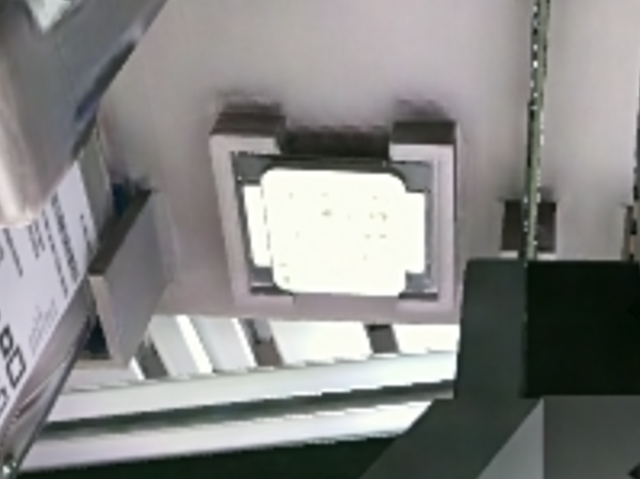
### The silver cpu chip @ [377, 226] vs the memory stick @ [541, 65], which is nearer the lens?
The memory stick, by the look of it.

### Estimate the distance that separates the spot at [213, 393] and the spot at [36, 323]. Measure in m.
Somewhere around 0.120 m.

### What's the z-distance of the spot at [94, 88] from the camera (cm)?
16.5 cm or so.

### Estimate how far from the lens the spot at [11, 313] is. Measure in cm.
The spot at [11, 313] sits about 25.1 cm away.

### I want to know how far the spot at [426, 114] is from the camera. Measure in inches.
Close to 11.3 in.

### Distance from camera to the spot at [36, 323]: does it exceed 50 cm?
Nope.

